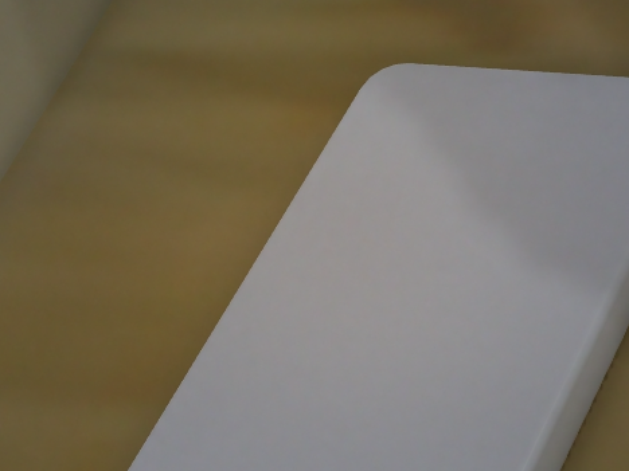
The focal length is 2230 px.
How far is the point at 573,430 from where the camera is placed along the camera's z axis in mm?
361

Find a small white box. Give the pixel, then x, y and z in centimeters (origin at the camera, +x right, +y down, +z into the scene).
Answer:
(344, 388), at (0.5, 2.6, 37.5)

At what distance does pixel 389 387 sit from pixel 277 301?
3.4cm

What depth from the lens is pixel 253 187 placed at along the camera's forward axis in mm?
438

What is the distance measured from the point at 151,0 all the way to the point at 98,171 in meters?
0.054

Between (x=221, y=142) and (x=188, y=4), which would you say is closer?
(x=221, y=142)

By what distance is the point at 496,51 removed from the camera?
0.441m

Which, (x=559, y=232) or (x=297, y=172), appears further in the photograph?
(x=297, y=172)

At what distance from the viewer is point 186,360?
0.410m

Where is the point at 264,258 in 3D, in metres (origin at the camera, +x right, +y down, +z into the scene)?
(-0.009, 0.004, 0.405)

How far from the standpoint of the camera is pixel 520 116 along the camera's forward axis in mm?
408

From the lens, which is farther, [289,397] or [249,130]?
[249,130]

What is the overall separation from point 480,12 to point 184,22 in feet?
0.231

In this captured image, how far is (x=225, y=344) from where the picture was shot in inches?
15.47

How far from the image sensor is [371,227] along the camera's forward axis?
1.315ft

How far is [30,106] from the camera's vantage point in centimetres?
47.6

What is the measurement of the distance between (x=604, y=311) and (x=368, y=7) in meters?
0.121

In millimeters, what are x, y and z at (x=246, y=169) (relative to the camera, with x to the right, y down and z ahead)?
(-13, -13, 442)
